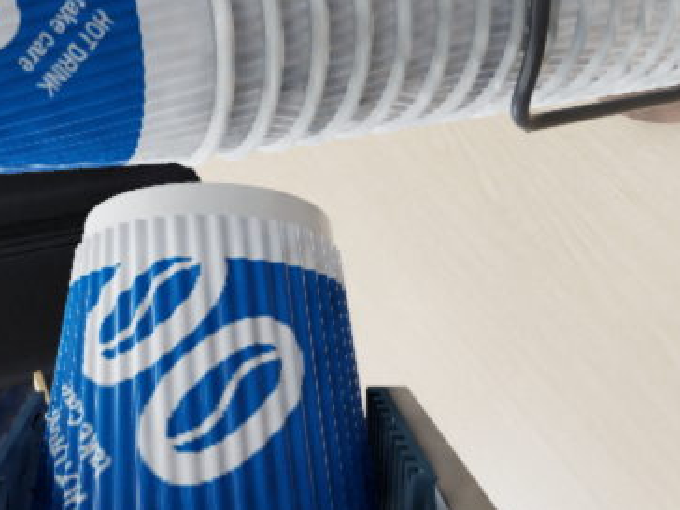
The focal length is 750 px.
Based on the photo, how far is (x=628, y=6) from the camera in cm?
27.4

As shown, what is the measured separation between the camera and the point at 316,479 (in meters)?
0.130

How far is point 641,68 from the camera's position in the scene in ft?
0.977

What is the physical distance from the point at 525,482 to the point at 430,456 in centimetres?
38.2

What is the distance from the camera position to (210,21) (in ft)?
0.617

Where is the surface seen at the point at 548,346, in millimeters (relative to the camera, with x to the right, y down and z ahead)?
(114, 51, 450)

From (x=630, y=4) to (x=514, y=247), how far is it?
0.199 metres

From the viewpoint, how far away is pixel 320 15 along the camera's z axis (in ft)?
0.667

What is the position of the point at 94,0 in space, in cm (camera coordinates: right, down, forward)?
(-6.1, -6.2, 17.4)

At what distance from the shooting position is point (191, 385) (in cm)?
12.7

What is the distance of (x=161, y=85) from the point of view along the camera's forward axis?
0.188 m

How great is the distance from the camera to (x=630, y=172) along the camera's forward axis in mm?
382

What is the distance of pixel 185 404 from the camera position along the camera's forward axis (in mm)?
125

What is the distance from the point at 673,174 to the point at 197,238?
288mm

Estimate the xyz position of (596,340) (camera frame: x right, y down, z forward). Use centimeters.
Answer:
(13.0, 4.5, 42.1)

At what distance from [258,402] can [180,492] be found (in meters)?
0.020
